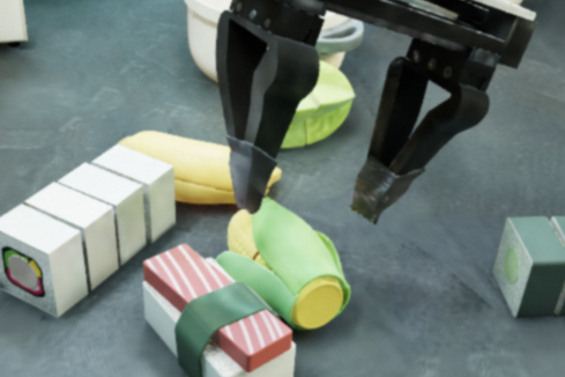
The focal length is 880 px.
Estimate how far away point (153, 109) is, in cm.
55.2
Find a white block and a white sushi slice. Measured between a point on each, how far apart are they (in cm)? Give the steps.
White block: pixel (161, 177), depth ≈ 43.3 cm
White sushi slice: pixel (128, 244), depth ≈ 43.2 cm
Difference across the image ≈ 3.7 cm
Depth difference = 43.3 - 43.2 = 0.1 cm
Distance = √(difference across the image² + depth difference²) = √(3.7² + 0.1²) = 3.7 cm
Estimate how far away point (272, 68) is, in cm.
32.6
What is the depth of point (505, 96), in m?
0.608
